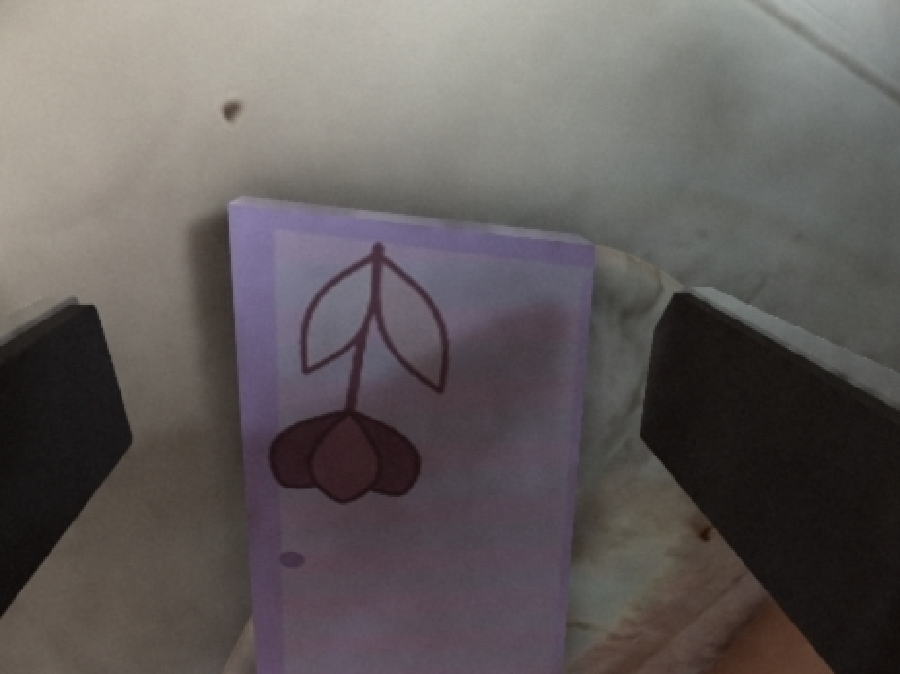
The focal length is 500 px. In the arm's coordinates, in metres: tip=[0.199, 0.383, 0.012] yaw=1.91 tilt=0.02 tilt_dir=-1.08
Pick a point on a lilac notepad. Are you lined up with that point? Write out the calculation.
Lilac notepad: at (387, 502)
Where the gripper would land: (389, 322)
Gap right in the picture ≈ 0.000 m
Gap up in the picture ≈ -0.043 m
Picture right, in the arm's axes = (cos(yaw), sin(yaw)) = (cos(1.91), sin(1.91)) = (-0.333, 0.943)
Picture up, in the arm's axes = (-sin(yaw), cos(yaw)) = (-0.943, -0.333)
Move = gap right * picture right + gap up * picture up = 0.000 * (-0.333, 0.943) + (-0.043) * (-0.943, -0.333) = (0.041, 0.014) m
Target = tip + move = (0.199, 0.383) + (0.041, 0.014) = (0.240, 0.397) m
Distance to move = sqrt(0.041^2 + 0.014^2) = 0.043 m
Lined up (within 0.02 m)? 0.043 >= 0.02, so no
